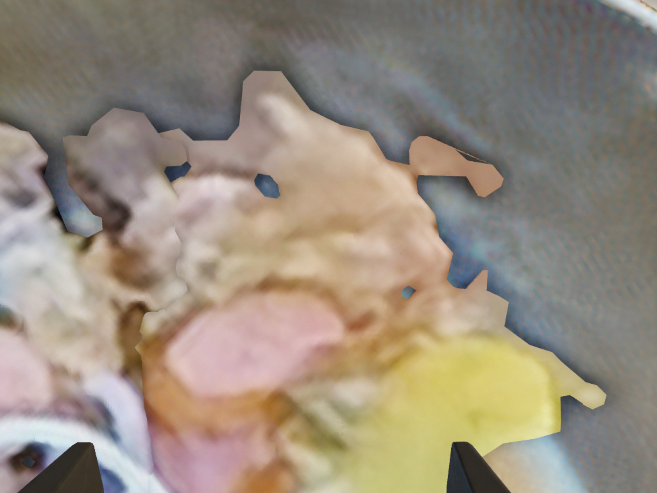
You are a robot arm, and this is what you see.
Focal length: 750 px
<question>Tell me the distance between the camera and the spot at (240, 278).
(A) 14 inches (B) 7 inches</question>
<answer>(B) 7 inches</answer>
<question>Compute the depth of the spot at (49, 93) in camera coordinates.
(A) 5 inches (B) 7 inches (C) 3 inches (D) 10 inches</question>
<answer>(B) 7 inches</answer>
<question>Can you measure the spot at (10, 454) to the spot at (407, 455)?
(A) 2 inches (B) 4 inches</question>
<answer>(B) 4 inches</answer>
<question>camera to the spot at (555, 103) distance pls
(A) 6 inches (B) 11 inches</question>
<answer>(A) 6 inches</answer>
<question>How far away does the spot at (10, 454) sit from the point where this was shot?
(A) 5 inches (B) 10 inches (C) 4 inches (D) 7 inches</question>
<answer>(D) 7 inches</answer>
